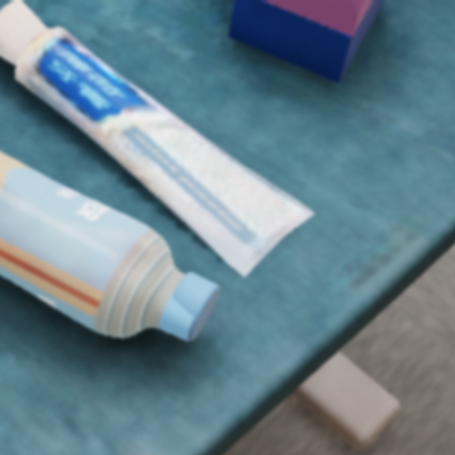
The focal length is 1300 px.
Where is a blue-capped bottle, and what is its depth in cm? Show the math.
Location: (40, 215)
Edges: (28, 290), (78, 193)
Size in the image = √((78 − 28)² + (290 − 193)²) = 109 px
Actual size ≈ 5.3 cm
Distance = focal length × actual size / size in the image = 1300 × 5.3 / 109 = 63.2 cm
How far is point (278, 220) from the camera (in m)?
0.681
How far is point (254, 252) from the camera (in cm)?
67.1
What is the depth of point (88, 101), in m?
0.692
